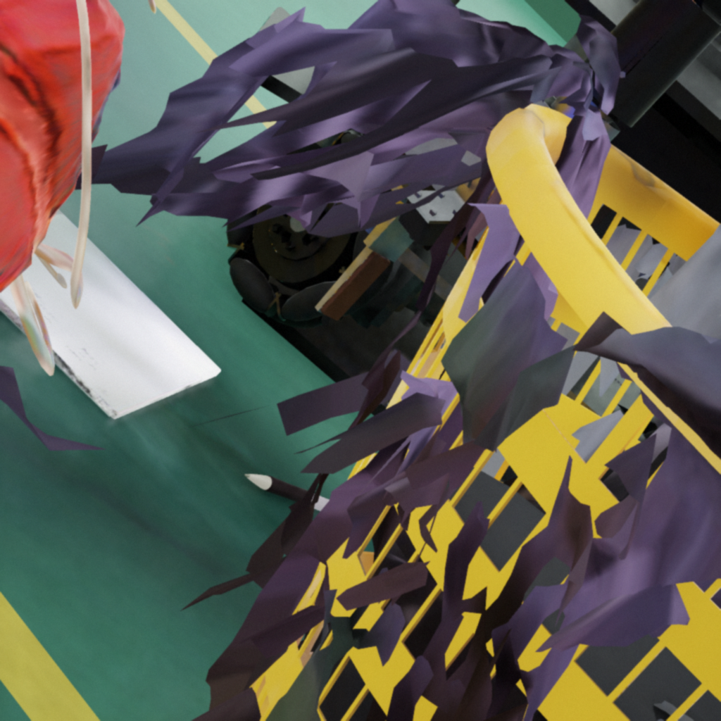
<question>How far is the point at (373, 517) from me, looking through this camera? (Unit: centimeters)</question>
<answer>93.3</answer>
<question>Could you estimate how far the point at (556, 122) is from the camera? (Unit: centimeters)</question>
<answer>105.8</answer>
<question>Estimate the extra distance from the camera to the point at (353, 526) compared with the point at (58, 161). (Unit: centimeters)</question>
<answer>12.3</answer>
